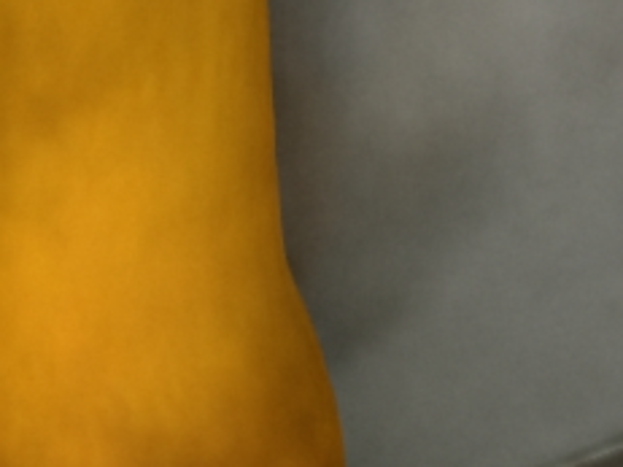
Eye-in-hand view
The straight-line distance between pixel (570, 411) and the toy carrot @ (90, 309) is eighty-six millimetres.
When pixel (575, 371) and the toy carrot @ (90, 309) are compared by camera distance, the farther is pixel (575, 371).
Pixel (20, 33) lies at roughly ninety-two millimetres from the camera.
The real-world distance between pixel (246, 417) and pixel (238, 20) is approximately thirty-five millimetres.
